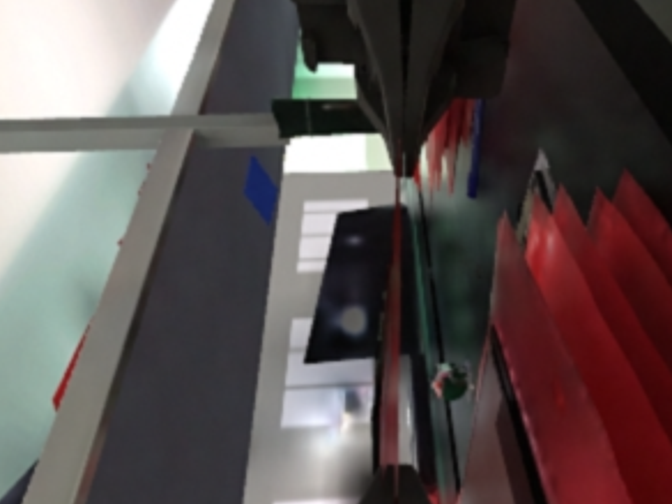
Query: Which is the more faraway one, the spot at [620, 194] or the spot at [348, 293]?
A) the spot at [348, 293] B) the spot at [620, 194]
Result: A)
Query: Find the distance between the spot at [408, 334] and the spot at [590, 120].
A) 113.9 centimetres B) 13.7 centimetres C) 56.2 centimetres D) 27.7 centimetres
Result: A)
Query: The spot at [590, 120]: more than 20 centimetres from the lens or not?
A) Yes B) No
Result: A)
Query: How far from the spot at [620, 194] is the spot at [348, 293]?
A) 184.5 centimetres B) 90.0 centimetres C) 264.3 centimetres D) 128.8 centimetres
Result: D)
